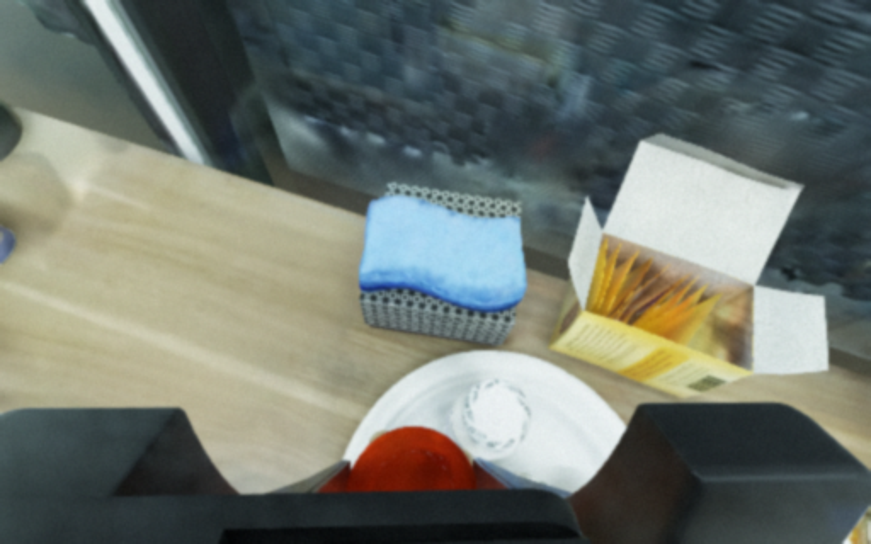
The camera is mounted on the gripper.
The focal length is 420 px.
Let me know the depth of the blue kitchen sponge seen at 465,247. 0.292 metres
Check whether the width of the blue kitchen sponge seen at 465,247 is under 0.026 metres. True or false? false
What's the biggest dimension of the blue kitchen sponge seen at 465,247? 0.110 metres
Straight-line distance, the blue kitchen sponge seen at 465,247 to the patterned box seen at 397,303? 0.061 metres
